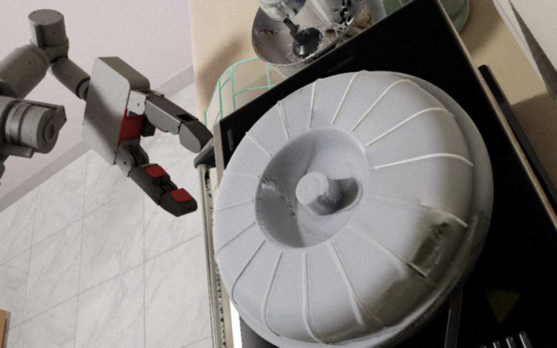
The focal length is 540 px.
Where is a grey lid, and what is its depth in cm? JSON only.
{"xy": [376, 212], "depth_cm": 45.1}
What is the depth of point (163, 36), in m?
2.687
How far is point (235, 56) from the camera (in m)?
1.245
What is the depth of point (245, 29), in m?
1.267
